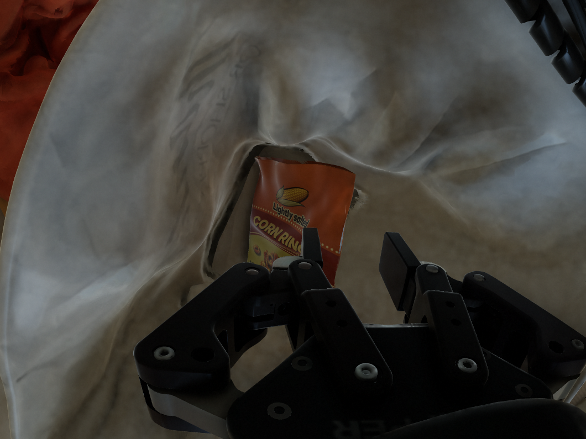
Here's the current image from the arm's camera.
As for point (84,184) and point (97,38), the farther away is point (84,184).
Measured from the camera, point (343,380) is 71 mm away.
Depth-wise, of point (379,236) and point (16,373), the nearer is point (16,373).
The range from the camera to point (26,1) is 225 mm.
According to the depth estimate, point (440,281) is 119 mm from the camera.
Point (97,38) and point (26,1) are 311 mm apart.
